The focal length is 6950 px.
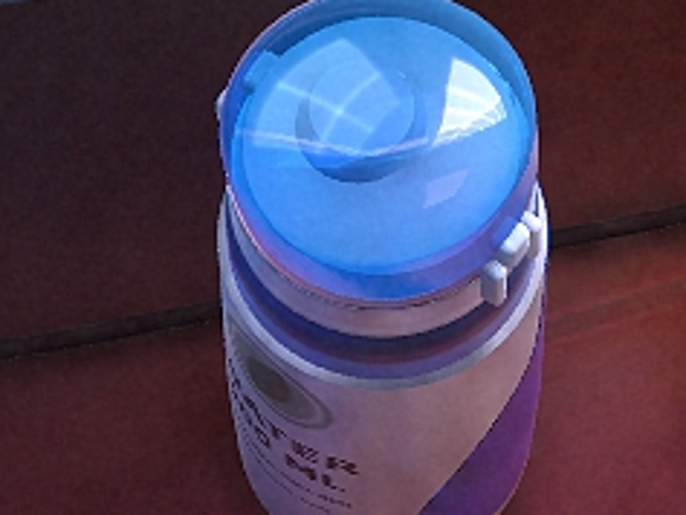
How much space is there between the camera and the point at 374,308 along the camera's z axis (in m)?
1.45

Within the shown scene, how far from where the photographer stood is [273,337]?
4.898 feet

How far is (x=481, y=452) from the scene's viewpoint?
5.087ft

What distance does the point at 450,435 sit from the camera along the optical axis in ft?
5.01

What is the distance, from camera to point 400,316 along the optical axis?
57.37 inches

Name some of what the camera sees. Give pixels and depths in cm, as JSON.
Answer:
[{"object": "black cable", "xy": [56, 342], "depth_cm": 163.2}, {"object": "white bottle", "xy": [383, 212], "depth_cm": 142.5}]

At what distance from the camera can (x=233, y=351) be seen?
153.4 centimetres

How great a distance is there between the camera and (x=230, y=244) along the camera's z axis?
1.49m

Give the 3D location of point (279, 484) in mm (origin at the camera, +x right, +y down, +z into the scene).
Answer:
(-14, 52, 1578)

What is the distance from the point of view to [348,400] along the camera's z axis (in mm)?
1499
